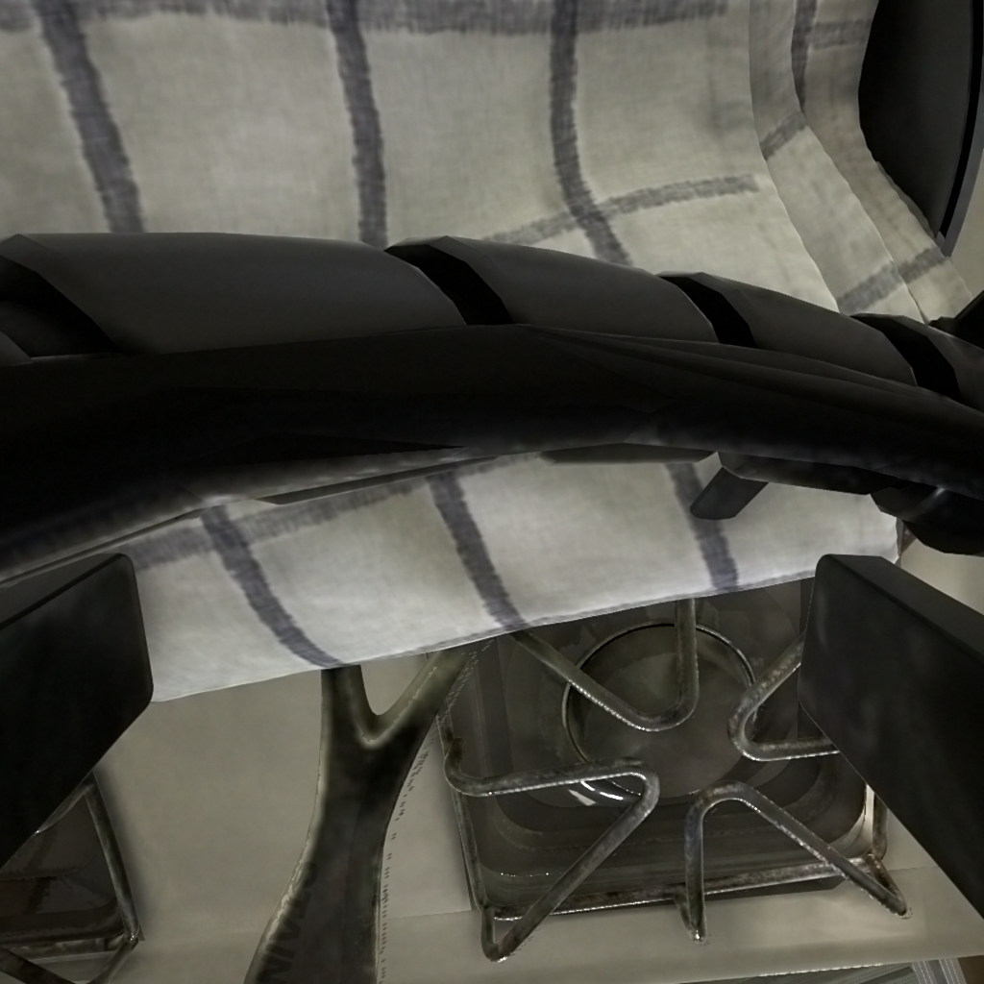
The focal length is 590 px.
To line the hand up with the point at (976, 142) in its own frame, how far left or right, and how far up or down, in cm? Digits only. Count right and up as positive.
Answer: (8.5, 6.8)
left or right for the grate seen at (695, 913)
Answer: right
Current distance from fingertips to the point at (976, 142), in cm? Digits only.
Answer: 11.4
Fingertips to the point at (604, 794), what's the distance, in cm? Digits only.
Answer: 28.3
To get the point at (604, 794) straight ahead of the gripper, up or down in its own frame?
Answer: down
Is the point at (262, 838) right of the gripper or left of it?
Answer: left
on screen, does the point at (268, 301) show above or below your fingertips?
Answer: above
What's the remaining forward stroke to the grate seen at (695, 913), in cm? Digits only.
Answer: 12.6
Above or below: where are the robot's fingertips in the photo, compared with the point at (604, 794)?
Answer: above
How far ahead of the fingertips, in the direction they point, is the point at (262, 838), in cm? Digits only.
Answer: 16.3
